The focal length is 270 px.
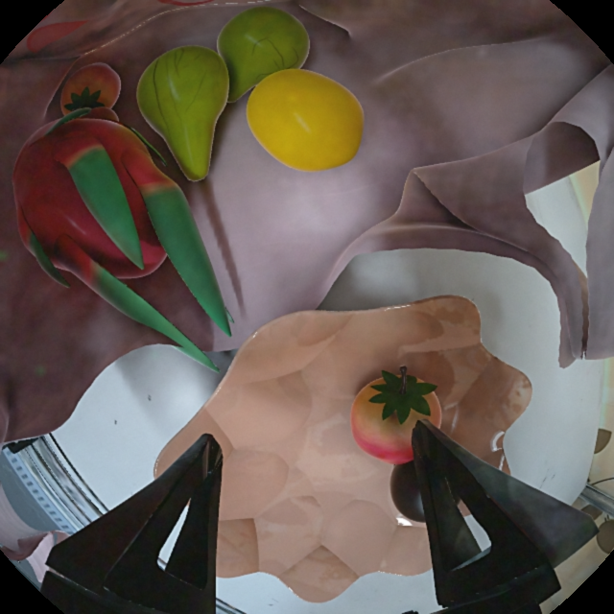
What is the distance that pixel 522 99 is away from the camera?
2.16 inches

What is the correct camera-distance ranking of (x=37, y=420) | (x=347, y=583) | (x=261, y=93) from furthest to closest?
(x=347, y=583), (x=261, y=93), (x=37, y=420)

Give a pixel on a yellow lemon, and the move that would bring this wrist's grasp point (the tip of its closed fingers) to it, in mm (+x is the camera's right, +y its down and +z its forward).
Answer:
(289, 106), offset (-13, -157, 17)

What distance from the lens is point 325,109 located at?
11.2 cm

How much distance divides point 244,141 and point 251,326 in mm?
130

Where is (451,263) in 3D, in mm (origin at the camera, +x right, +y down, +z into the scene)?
(115, -35, 192)

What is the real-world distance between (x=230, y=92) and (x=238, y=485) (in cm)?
27.4

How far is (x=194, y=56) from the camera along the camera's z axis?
0.318 feet

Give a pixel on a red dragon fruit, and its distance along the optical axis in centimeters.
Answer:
[65, 205], 8.3 centimeters

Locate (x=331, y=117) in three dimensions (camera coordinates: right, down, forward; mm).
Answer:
(13, -97, 114)

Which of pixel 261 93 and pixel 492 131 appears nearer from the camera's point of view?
pixel 492 131

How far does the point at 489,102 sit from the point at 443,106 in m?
0.032

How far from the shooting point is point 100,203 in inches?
3.48

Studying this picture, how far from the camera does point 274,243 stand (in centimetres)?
16.9

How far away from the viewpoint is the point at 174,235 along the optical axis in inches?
4.83

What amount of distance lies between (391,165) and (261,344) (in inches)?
4.61

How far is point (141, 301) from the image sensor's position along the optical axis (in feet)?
0.381

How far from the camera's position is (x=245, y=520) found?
5.83 inches

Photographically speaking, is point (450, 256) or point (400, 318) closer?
point (400, 318)

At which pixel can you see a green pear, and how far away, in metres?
[170, 103], 0.109 metres
